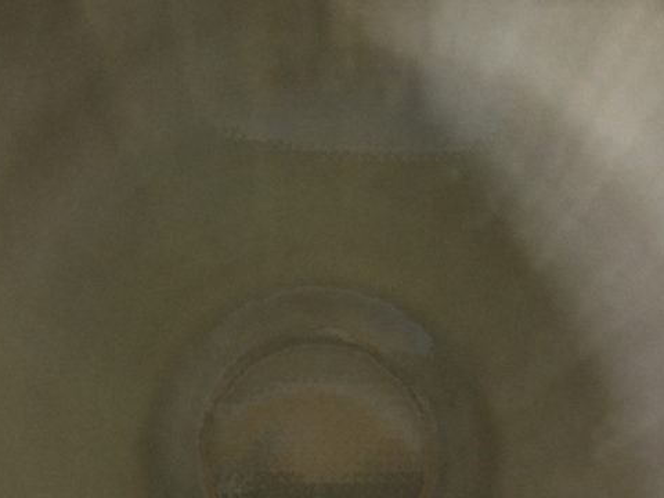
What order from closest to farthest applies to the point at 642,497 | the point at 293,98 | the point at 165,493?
the point at 642,497
the point at 293,98
the point at 165,493

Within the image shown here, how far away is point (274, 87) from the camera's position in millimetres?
90

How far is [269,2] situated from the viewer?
0.256ft

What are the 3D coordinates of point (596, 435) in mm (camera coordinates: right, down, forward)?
(35, 25, 84)

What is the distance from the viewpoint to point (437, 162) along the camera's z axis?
0.327 feet

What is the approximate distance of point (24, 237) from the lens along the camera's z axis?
0.233 feet

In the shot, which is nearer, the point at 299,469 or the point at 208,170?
the point at 208,170

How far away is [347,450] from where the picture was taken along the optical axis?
127mm

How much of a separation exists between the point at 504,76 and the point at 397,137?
0.022m

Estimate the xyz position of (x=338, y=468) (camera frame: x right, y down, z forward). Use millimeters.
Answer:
(1, 44, 125)

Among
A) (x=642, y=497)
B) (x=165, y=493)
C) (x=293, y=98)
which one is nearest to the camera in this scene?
(x=642, y=497)

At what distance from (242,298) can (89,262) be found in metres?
0.048

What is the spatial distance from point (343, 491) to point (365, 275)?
1.71 inches

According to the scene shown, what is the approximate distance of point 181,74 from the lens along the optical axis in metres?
0.081

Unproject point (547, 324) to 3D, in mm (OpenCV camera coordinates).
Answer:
(34, 12, 99)

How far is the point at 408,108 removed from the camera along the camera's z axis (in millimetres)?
93

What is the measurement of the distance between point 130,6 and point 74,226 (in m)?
0.029

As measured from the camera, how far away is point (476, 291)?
11.5cm

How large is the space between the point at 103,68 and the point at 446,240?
0.215ft

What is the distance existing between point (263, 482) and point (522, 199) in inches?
2.90

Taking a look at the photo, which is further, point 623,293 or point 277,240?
point 277,240

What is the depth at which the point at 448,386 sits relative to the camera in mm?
130
